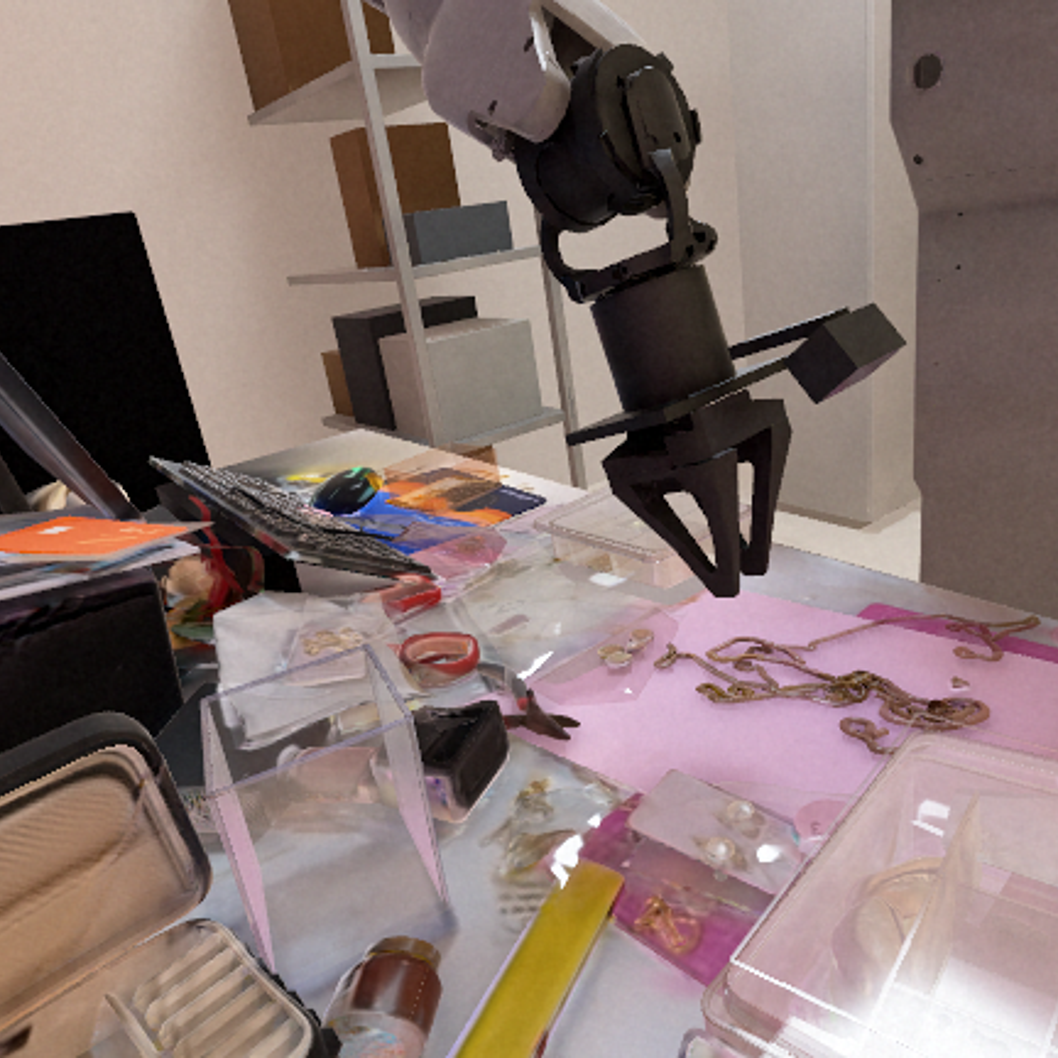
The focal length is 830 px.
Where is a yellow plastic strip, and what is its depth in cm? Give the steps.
Pixel: (537, 983)
Edges: (512, 952), (575, 990)
Span in the image = √((575 − 512)² + (990 − 952)²) = 74 px
True span ≈ 3.0 cm
Depth = focal length × true span ÷ span in the image = 830 × 3.0 ÷ 74 = 33.6 cm
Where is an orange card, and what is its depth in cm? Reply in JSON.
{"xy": [30, 540], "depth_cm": 46.2}
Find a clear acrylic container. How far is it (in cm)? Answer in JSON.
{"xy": [351, 877], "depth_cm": 33.9}
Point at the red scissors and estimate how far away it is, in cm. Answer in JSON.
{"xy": [442, 645], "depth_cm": 57.4}
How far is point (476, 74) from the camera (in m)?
0.40
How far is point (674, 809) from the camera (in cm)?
38.0
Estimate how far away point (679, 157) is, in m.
0.36
